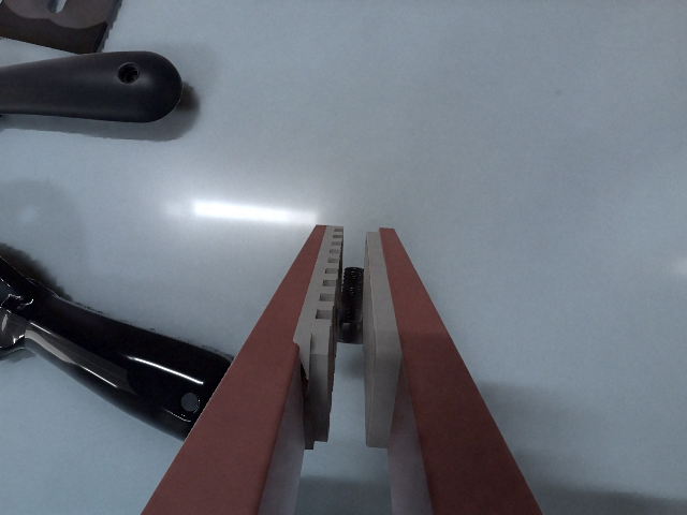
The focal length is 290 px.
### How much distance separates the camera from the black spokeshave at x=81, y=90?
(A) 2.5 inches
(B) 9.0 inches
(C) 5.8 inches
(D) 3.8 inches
D

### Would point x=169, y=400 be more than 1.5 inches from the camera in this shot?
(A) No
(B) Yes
B

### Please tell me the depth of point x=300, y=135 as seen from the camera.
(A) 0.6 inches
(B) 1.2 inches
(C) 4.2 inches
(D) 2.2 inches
C

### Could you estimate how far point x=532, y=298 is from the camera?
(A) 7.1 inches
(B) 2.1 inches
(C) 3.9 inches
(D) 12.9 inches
C

